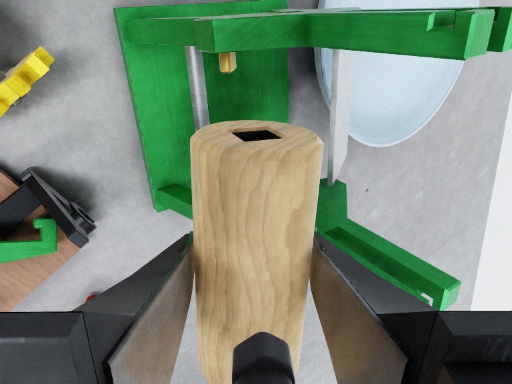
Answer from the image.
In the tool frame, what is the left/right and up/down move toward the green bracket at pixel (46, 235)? 10.9 cm to the left, then 2.8 cm down
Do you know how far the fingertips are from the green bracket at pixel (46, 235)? 12.5 cm
